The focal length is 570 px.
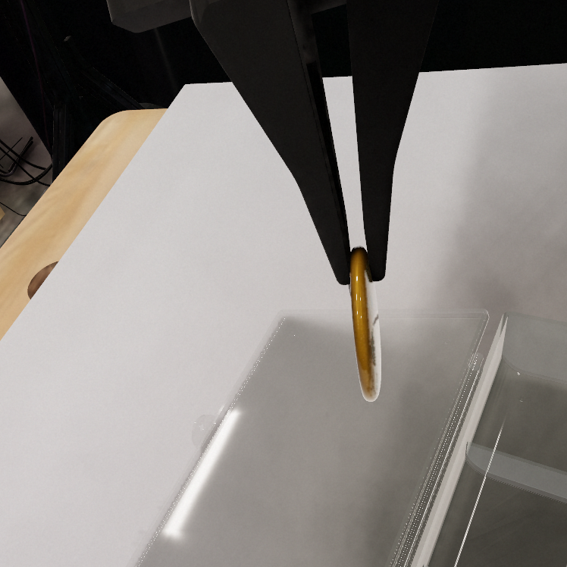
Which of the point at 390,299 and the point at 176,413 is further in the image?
the point at 390,299

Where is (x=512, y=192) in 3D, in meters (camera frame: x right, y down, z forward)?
(0.143, -0.055, 0.394)

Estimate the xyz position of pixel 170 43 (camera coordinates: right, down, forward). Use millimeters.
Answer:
(-292, -600, 1512)

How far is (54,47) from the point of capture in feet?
4.391

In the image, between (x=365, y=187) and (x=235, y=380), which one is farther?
(x=235, y=380)

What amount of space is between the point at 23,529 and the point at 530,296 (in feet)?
0.996

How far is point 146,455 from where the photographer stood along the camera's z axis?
30.2cm

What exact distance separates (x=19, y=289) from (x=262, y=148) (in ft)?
0.761

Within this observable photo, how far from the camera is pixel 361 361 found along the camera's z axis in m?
0.149

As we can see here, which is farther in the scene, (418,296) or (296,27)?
(418,296)

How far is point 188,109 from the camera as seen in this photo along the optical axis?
55.6 cm

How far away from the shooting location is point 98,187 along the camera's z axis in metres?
0.539

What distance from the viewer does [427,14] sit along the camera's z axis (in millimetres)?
126

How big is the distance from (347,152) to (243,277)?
140 mm

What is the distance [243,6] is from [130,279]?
0.999ft

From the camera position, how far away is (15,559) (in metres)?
0.270

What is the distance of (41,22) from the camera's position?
1297 millimetres
